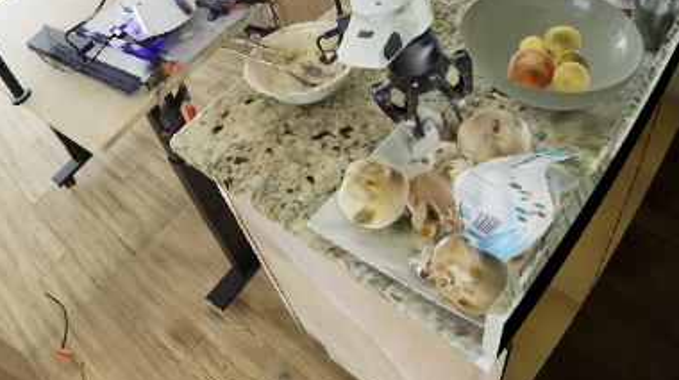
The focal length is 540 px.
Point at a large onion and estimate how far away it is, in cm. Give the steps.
Position in the image: (385, 195)
Edge pixels: (348, 166), (398, 216)
Apparent size = √((398 − 348)² + (216 − 166)²) = 71 px
Actual size ≈ 8.8 cm
Distance = focal length × actual size / apparent size = 540 × 8.8 / 71 = 66.9 cm
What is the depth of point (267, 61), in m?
0.909
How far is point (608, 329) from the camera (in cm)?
147.4
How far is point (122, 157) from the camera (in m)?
2.320
